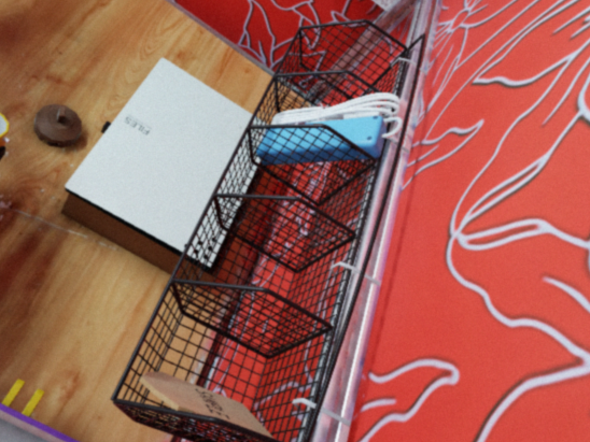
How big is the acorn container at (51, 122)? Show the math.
Real size ≈ 6.8 cm
Opposite edges: (53, 146), (61, 105)
Apparent size = sqrt((61 - 53)^2 + (146 - 105)^2) = 42 px
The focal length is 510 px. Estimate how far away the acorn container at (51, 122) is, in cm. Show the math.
Depth = focal length * real size / apparent size = 510 * 6.8 / 42 = 82.6 cm
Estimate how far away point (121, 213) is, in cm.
72.5
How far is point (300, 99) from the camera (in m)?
1.146
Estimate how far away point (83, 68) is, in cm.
89.1
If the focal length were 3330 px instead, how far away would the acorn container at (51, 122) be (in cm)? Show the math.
Depth = focal length * real size / apparent size = 3330 * 6.8 / 42 = 539.1 cm
